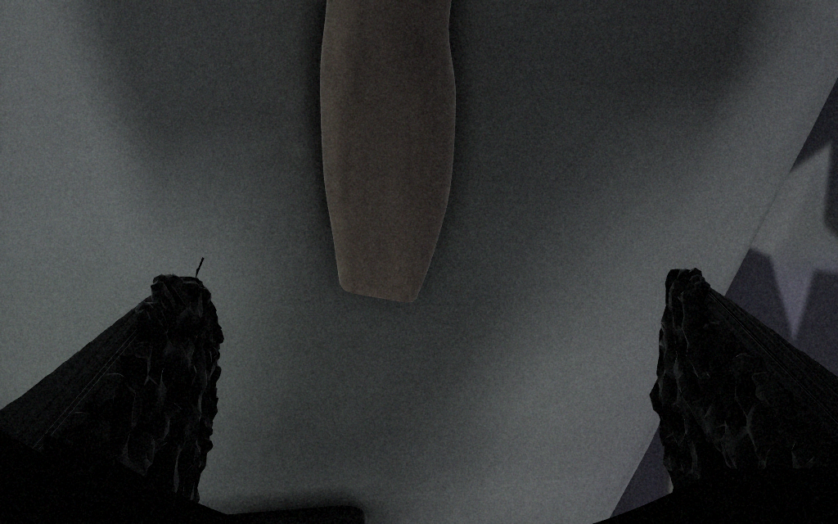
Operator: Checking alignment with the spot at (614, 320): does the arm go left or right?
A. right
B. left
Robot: A
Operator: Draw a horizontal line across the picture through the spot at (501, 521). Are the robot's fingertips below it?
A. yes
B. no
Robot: B
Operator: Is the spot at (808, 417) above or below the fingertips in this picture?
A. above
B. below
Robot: B
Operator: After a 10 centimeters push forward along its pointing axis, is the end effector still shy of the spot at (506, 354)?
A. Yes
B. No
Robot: B
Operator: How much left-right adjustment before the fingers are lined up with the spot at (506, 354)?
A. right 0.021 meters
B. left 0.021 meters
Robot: A
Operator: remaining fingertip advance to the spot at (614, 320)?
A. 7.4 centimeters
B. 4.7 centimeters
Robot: A
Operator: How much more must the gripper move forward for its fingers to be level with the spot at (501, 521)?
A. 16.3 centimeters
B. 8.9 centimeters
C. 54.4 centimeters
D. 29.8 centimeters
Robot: B
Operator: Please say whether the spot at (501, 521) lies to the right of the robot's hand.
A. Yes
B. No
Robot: A
